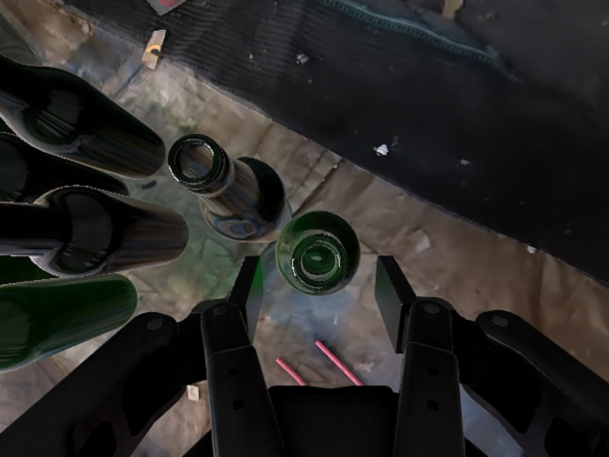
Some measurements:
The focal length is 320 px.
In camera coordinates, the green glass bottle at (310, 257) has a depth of 0.393 m.
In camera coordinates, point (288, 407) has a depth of 0.070 m.
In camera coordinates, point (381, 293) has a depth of 0.134 m.
